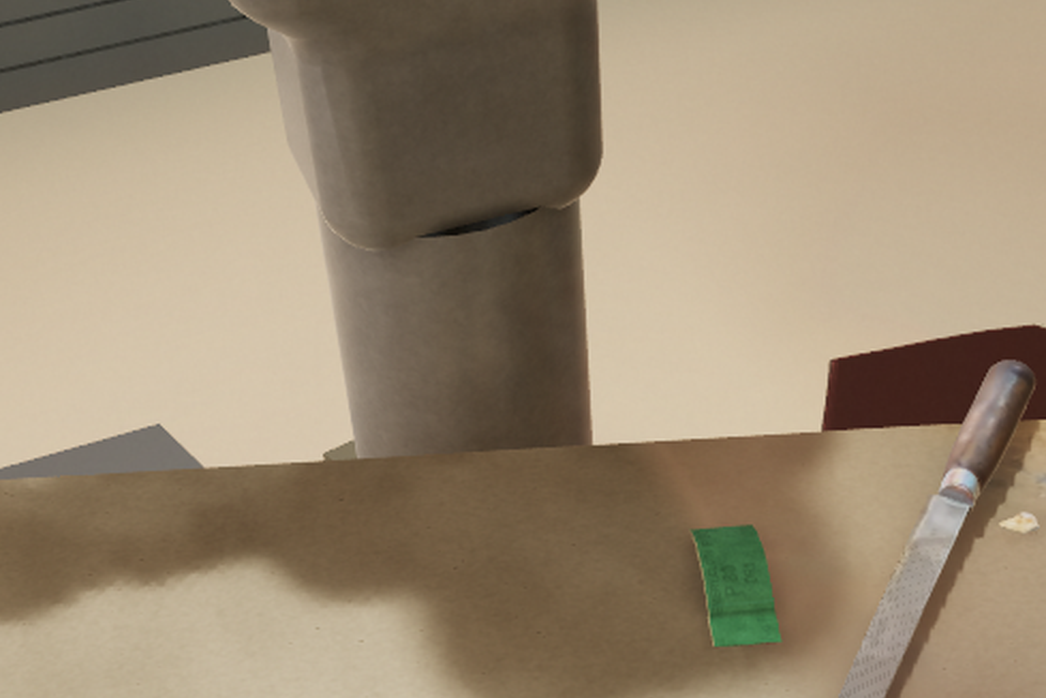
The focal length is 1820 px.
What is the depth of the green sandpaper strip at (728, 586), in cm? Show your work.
Real size ≈ 3.6 cm
Edge pixels: (706, 591), (769, 578)
Apparent size = √((769 − 706)² + (591 − 578)²) = 64 px
Depth = focal length × real size / apparent size = 1820 × 3.6 / 64 = 102.4 cm
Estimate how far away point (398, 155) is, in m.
1.049
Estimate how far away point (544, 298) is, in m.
1.151
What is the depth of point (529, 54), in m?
1.034
